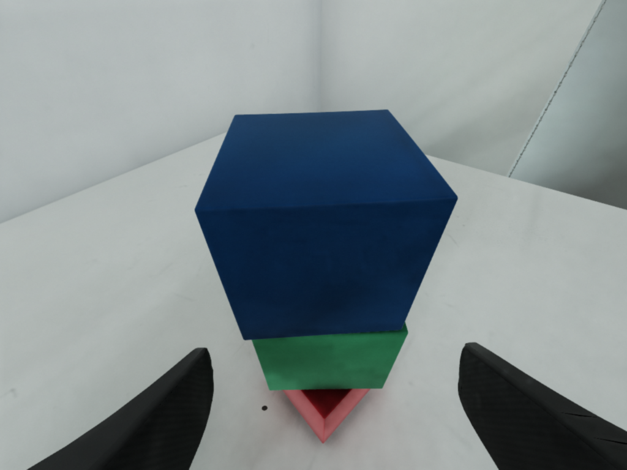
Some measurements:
What is the distance between the camera and the red cube at (312,409)? Tell me briefly. About 4.6 inches from the camera.
Guess how far the spot at (616,247) is from the lens. Tell me briefly. 9.8 inches, roughly.
How far does the camera sit from the spot at (449,448)? Answer in a sentence. The spot at (449,448) sits about 5.6 inches away.
Which object has the greater depth, the blue cube at (272,191) or the green cube at (292,358)? Answer in a sentence. The green cube is further away.
What distance is the spot at (478,270) from the camera at? Tell me briefly. Estimated at 9.1 inches.
Compared with the spot at (460,243), is the spot at (209,396) closer to the camera? yes
What's the distance from my viewpoint to the spot at (460,457)? Answer in a sentence. Its depth is about 5.5 inches.
